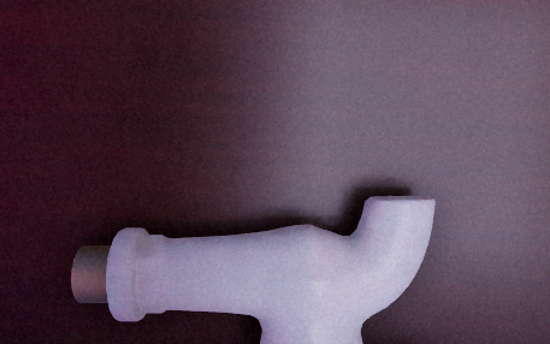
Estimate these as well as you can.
Question: Straight-line distance, the spot at pixel [262, 268] to the white faucet seen at [299, 286]? A rough figure will do. Tell me briefly.
Answer: Approximately 1 centimetre.

Question: How far does the white faucet seen at [299, 286] lie from the point of view of this shot? A rough figure will do. Tell me briefly.
Answer: Depth: 15 centimetres.

Question: Estimate, in the real 3D scene, the distance from the spot at pixel [237, 244] to the spot at pixel [122, 268]. A rough figure will do. Tell me briefly.
Answer: Looks like 3 centimetres.

Question: What distance is the spot at pixel [237, 244] from the camera at? A rough figure will do. Tell me briefly.
Answer: Close to 16 centimetres.

Question: What is the direct line distance between the spot at pixel [158, 285] and the spot at pixel [188, 273]? A rough figure will do. Tell me briefly.
Answer: Around 1 centimetre, point to point.

